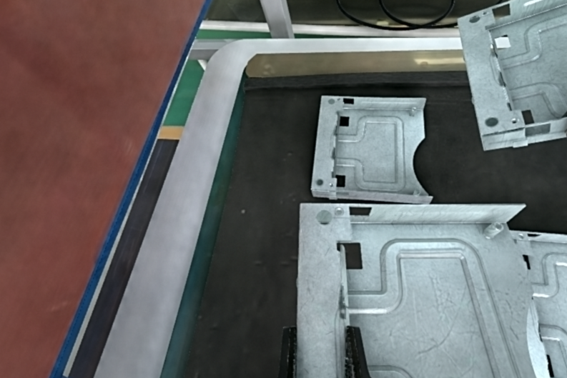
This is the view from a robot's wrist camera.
From this photo, how wide is the silver metal accessory at column 369, row 168, in cm? No need to be exact.
=> 11
Estimate how far from the lens the silver metal accessory at column 369, row 168 is. In cm, please. No need to be exact.
=> 32
